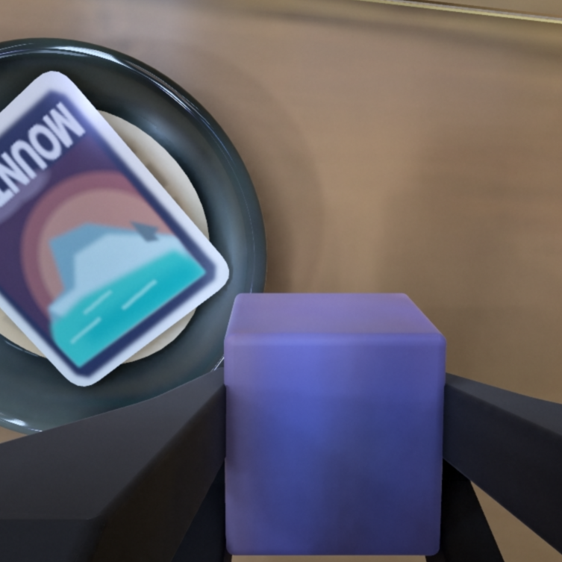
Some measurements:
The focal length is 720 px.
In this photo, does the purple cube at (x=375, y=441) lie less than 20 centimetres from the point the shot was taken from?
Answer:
Yes.
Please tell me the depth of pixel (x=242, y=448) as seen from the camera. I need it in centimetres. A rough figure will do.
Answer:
9 centimetres.
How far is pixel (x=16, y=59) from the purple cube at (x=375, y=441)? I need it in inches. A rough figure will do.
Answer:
4 inches.
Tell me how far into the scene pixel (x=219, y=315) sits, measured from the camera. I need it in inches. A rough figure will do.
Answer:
7 inches.
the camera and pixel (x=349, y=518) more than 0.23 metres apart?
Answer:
No.
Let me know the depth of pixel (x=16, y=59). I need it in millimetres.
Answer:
150 millimetres.
